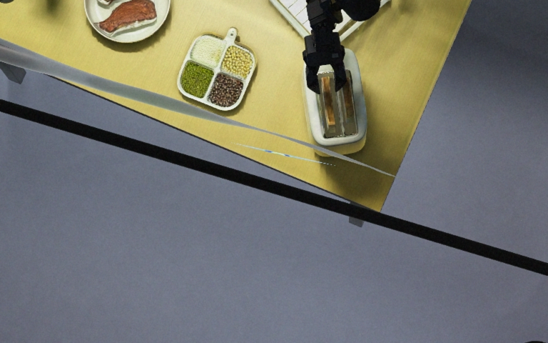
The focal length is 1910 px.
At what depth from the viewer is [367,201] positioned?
4567 millimetres

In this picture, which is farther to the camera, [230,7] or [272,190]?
[230,7]

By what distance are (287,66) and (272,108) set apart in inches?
4.26

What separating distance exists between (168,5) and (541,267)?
63.15 inches

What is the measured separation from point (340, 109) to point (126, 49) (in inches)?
22.58

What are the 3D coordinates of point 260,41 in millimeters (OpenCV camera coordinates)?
(-32, -314, 4640)

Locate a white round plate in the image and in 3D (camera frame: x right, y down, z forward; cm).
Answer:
(100, 9), at (-42.3, -39.4, 466.2)

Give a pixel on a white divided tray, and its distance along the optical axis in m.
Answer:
[233,35], 4.622 m

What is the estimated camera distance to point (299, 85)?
4.619 m

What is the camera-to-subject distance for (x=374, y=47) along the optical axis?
182.26 inches

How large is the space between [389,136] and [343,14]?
12.55 inches

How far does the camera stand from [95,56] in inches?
182.91

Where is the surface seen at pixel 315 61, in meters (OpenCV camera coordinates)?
(0.094, -0.245, 4.288)

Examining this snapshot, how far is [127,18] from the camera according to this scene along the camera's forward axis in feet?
15.208

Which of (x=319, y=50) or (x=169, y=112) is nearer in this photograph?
(x=319, y=50)

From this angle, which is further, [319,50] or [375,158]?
[375,158]

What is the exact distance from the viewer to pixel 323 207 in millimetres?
3360

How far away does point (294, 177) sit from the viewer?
459.0 centimetres

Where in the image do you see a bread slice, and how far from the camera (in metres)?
[327, 107], 4.413 metres

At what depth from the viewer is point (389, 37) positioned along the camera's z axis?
4.633 meters
